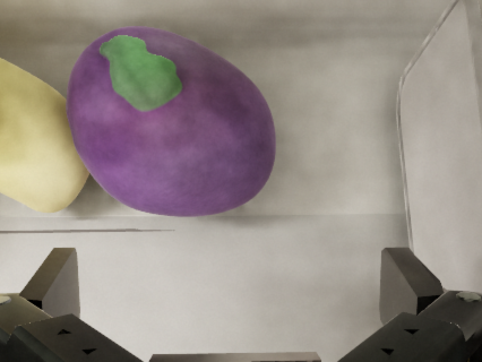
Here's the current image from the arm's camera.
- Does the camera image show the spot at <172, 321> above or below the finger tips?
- In the camera image, the spot at <172, 321> is below the finger tips.
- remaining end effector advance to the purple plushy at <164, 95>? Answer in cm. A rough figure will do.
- Roughly 4 cm ahead of the tips.
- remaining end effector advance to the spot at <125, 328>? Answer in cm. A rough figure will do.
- Roughly 7 cm ahead of the tips.
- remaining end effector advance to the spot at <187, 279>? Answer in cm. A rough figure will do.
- Roughly 8 cm ahead of the tips.
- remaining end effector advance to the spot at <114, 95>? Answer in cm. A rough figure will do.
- Roughly 5 cm ahead of the tips.
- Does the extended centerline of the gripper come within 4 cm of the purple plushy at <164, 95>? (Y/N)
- N
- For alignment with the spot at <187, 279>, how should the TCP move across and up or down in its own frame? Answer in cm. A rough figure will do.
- It's 2 cm left and 3 cm down.
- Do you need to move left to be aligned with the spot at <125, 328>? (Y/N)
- Y
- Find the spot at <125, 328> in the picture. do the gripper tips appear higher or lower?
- The gripper tips are higher in the picture.
